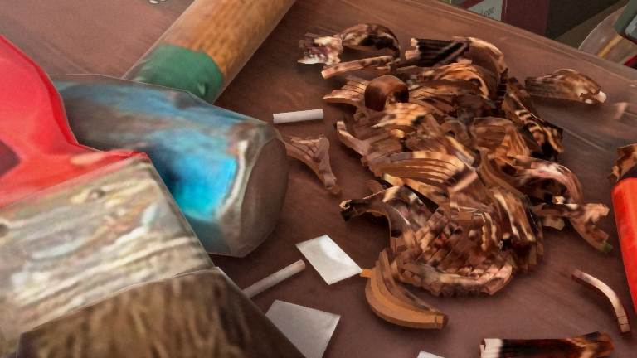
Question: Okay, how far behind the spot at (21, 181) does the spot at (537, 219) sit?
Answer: approximately 0.043 meters

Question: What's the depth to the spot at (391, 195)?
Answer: approximately 0.249 meters

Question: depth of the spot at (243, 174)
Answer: approximately 0.222 meters

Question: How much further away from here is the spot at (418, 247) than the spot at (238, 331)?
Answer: approximately 0.056 meters

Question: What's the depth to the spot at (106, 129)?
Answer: approximately 0.233 meters

